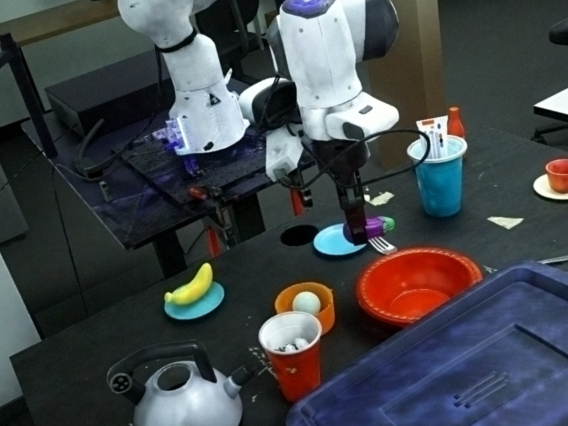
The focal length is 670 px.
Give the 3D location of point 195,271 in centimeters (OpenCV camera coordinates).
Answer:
(-15.7, 10.4, 118.2)

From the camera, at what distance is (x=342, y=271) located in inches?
43.15

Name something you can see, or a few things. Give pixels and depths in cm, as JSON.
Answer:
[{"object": "bar clamp", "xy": [227, 233], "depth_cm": 136.0}, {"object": "teal cup", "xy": [442, 198], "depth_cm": 115.4}, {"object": "purple eggplant", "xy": [381, 222], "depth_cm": 98.4}, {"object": "silver kettle", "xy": [172, 419], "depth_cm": 78.6}, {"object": "yellow banana", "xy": [193, 292], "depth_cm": 108.0}]

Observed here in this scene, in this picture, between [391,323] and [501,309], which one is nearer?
[501,309]

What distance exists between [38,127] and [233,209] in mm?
589

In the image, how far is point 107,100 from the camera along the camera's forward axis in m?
1.815

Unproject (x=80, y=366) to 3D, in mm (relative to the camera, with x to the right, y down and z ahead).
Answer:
(-309, 232, 1017)

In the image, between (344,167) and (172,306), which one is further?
(172,306)

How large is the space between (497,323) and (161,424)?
0.404m

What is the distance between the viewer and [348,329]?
97.1 cm

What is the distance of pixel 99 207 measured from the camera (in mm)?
1460

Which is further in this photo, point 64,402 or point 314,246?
point 314,246

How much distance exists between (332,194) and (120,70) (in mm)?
1163

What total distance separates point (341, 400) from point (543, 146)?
0.816 meters

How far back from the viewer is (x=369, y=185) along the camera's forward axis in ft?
4.368

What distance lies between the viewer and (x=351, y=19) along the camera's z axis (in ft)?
2.929

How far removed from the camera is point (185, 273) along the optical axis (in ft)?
3.881

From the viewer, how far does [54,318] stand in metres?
2.489
